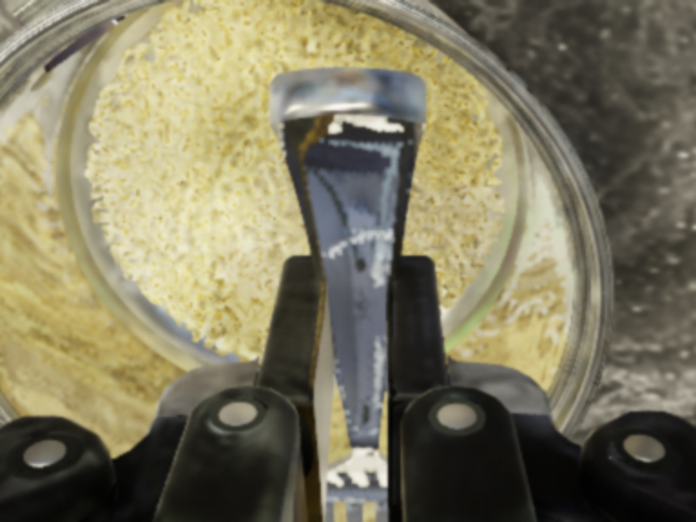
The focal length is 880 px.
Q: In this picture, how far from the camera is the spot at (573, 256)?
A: 0.221 meters
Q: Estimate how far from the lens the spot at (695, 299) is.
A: 0.327 meters
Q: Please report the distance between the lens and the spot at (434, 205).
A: 0.302 meters
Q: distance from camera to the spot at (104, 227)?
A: 0.312 meters
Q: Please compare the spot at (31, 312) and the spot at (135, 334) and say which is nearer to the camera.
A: the spot at (31, 312)
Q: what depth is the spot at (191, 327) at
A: 0.328 meters
